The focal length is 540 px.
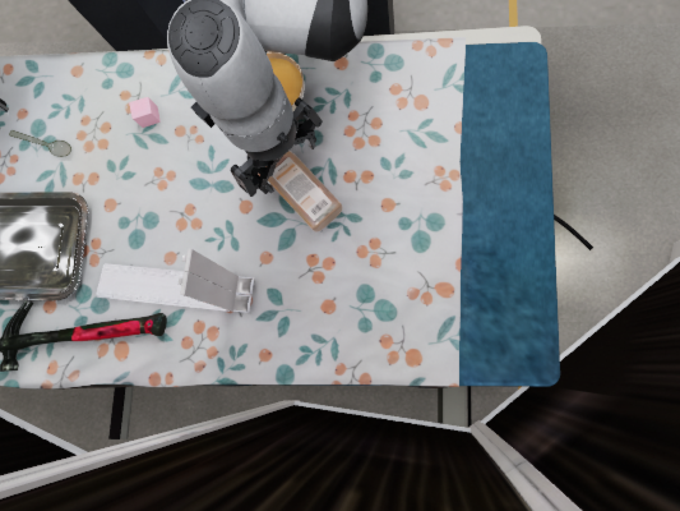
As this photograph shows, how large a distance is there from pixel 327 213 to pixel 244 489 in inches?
17.19

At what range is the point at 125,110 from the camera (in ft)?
3.295

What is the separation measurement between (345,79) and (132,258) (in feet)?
1.577

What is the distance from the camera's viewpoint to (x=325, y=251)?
35.49 inches

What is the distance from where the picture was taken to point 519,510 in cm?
65.6

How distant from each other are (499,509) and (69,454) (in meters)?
1.330

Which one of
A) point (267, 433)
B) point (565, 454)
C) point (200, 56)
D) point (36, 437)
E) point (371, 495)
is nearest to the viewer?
point (200, 56)

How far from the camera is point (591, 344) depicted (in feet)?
4.379

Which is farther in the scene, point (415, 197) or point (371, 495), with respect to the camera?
point (415, 197)

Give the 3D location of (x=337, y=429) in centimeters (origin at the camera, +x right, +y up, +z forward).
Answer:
(-0.5, -36.1, 113.0)

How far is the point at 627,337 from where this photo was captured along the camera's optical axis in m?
1.121

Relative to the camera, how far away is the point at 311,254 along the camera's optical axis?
0.903 m

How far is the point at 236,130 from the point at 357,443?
0.630 metres

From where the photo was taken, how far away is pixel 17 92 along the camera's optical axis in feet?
3.421

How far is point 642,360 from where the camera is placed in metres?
0.901

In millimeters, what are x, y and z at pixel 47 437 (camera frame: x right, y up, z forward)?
(-831, -518, 1588)

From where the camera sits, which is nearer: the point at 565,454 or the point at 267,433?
the point at 565,454
